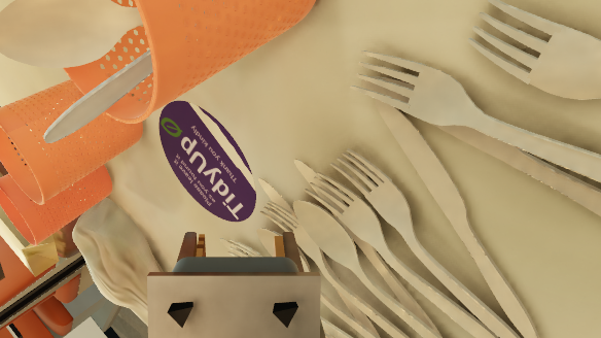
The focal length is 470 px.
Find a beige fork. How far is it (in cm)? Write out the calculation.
Pixel: (561, 62)
Endpoints: (544, 91), (569, 27)
Size in pixels = sqrt((569 - 544)^2 + (91 - 27)^2) = 69 px
Physical size ≈ 2.4 cm
Depth = focal length * physical size / size in pixels = 470 * 2.4 / 69 = 16.3 cm
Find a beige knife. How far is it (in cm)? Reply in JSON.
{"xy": [505, 293], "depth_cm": 24.7}
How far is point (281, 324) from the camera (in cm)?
7.4
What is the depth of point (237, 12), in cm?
18.6
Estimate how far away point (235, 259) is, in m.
0.089
